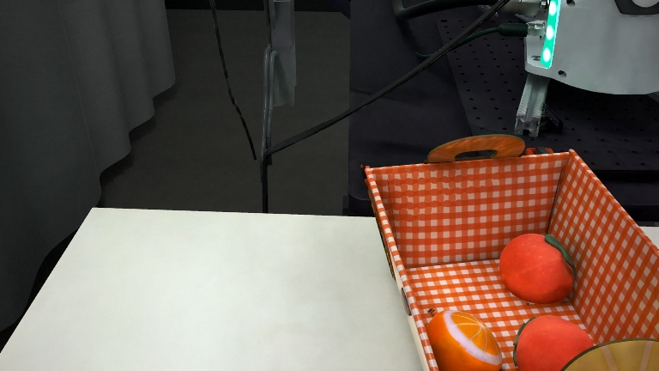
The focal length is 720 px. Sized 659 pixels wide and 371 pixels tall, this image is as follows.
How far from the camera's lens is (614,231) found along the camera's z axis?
52.9 centimetres

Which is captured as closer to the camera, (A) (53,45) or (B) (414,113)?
(B) (414,113)

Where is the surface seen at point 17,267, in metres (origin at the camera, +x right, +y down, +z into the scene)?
(-0.693, 0.182, 1.606)

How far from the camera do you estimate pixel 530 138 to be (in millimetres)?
789

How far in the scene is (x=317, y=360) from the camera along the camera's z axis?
1.766 feet

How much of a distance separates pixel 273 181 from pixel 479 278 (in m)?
1.657

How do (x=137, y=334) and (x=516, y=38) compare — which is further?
(x=516, y=38)

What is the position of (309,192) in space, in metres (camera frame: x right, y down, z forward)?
(-0.061, 0.022, 2.171)

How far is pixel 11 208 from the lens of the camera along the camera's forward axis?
1595 mm

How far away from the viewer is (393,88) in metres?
0.781

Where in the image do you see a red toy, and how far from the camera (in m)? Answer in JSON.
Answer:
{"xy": [544, 258], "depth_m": 0.566}

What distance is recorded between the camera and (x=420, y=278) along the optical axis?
1.970ft

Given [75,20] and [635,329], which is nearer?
[635,329]

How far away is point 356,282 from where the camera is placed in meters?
0.615

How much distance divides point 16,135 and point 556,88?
4.051ft

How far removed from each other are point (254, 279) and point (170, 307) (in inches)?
2.93

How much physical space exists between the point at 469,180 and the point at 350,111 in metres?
0.230

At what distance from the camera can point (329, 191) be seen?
2179 mm
